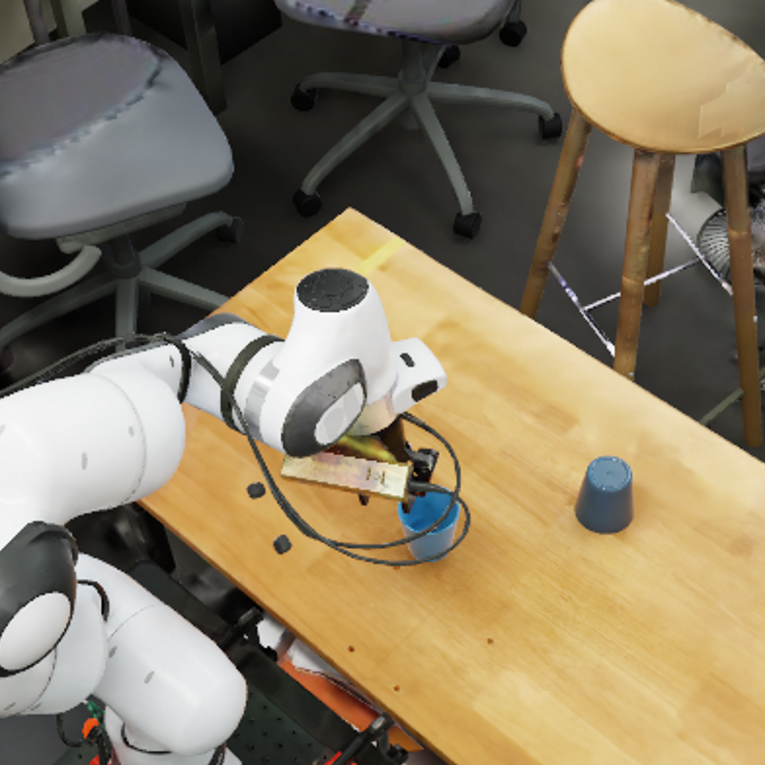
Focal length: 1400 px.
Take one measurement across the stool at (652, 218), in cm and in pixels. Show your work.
Physical size ~ 37.8 cm
Edges: (546, 210), (751, 226)
Apparent size = sqrt((751 - 546)**2 + (226 - 210)**2) = 206 px
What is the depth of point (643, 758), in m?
1.627
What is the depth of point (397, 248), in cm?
215.6
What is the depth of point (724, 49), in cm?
233.1
